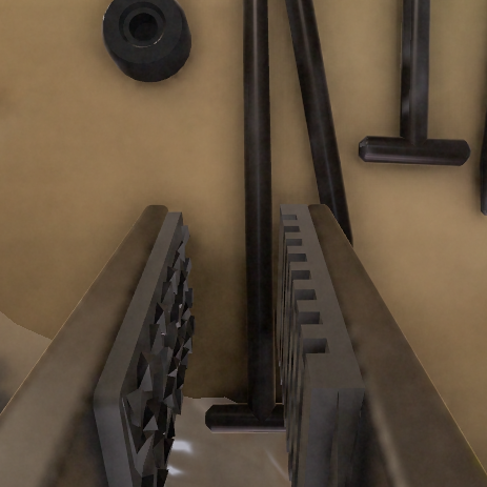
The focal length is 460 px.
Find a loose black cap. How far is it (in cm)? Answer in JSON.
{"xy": [130, 26], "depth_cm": 8.2}
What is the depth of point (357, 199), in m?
0.085
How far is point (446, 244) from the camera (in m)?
0.084
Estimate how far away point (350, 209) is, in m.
0.085
